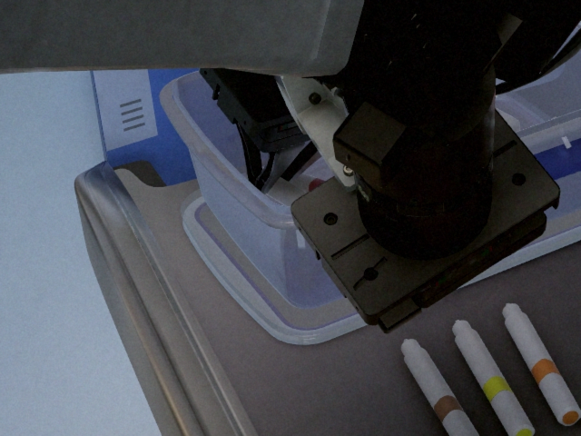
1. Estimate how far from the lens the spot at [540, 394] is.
87.1cm.
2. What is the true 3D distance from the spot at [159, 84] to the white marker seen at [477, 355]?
33.9cm.
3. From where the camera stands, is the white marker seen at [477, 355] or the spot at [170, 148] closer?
The white marker seen at [477, 355].
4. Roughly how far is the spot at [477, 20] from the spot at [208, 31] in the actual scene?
11.6cm.
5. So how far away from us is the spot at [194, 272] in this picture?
99.2cm.
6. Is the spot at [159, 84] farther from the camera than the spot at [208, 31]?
Yes.
